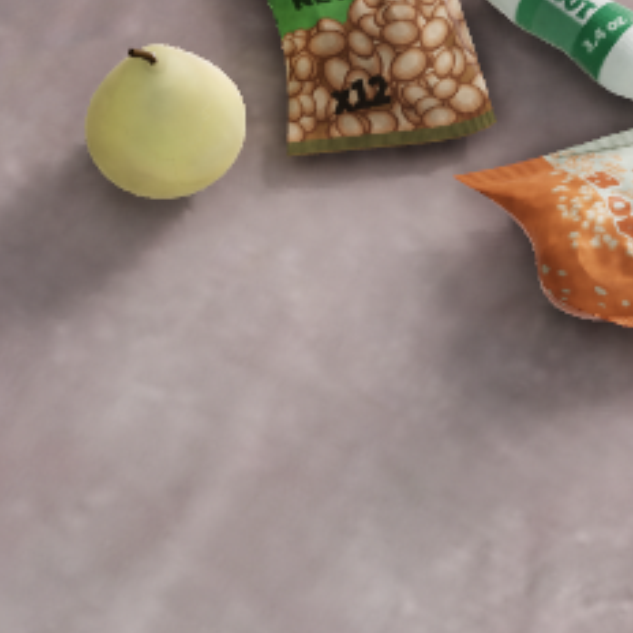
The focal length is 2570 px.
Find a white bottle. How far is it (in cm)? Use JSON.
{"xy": [544, 12], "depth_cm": 123.8}
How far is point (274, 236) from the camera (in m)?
1.208
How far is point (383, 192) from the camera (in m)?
1.221
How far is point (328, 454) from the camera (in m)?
1.150
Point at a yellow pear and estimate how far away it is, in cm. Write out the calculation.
Position in the image: (145, 140)
Edges: (113, 182), (215, 68)
Span in pixels = √((215 − 113)² + (182 − 68)²) = 153 px
Physical span ≈ 7.0 cm
Distance from the camera = focal length × physical span ÷ span in pixels = 2570 × 7.0 ÷ 153 = 117.6 cm
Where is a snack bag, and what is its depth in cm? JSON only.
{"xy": [339, 15], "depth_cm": 124.4}
